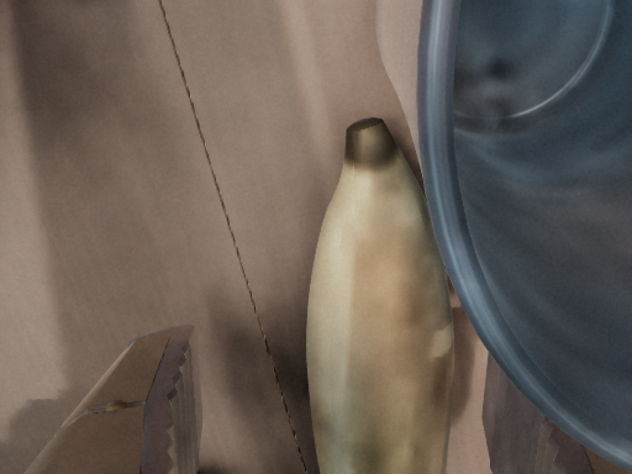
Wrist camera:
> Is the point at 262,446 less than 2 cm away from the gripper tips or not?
No
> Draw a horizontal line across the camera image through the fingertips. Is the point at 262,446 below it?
Yes.
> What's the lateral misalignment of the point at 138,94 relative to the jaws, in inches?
Best guess: 1.8 in left.
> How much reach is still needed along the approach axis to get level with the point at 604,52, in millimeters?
Around 11 mm to go.
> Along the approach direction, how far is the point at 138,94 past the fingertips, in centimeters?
Estimated 1.3 cm.
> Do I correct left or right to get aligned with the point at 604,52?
Confirmed: right.
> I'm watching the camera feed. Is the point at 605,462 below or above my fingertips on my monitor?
The point at 605,462 appears below the fingertips in the photo.
